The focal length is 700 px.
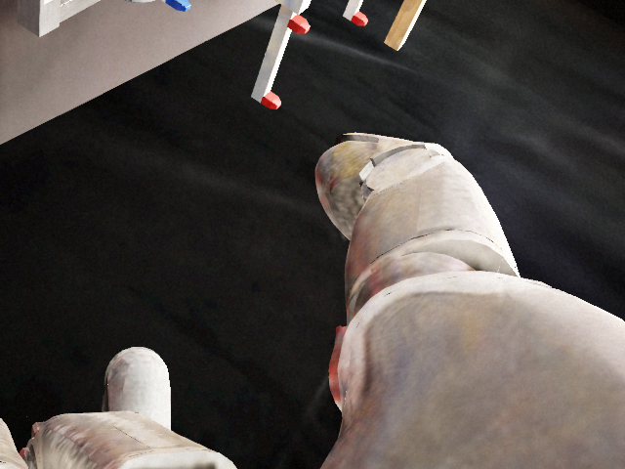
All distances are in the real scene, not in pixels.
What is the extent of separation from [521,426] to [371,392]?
0.017 meters

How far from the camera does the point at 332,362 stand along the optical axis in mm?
80

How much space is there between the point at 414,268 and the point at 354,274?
1.1 centimetres

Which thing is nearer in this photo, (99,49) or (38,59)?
(38,59)

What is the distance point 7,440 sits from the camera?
0.071 meters

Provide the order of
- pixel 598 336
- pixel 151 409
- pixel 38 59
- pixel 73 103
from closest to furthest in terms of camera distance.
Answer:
pixel 598 336, pixel 151 409, pixel 38 59, pixel 73 103

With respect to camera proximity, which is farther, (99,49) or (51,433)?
(99,49)

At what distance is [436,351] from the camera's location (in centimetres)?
6.4

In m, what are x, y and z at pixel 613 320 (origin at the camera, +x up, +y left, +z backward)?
(-0.008, -0.026, -0.061)

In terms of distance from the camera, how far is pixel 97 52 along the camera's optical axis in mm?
539

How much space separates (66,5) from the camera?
0.403m

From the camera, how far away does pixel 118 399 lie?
6.08 inches

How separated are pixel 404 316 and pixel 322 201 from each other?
0.055m

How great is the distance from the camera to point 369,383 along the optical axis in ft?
0.217

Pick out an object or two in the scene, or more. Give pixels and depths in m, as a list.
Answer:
- trailer (292,17): 0.388 m
- wooden bar (413,12): 0.491 m

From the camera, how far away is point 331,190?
4.56 inches

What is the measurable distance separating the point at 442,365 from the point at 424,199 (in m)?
0.036

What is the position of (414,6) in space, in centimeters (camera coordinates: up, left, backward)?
(15.9, -7.1, -48.8)
